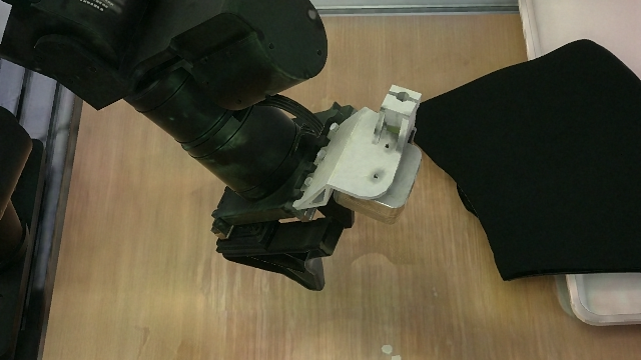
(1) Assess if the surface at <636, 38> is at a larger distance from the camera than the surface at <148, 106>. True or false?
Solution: true
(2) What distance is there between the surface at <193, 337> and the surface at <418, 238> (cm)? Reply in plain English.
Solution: About 19 cm.
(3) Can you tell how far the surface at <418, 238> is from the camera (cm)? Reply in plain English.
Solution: The depth is 96 cm.
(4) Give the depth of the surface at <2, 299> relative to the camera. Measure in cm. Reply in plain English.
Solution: 91 cm, roughly.
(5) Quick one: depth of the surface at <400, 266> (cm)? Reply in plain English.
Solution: Depth: 94 cm.
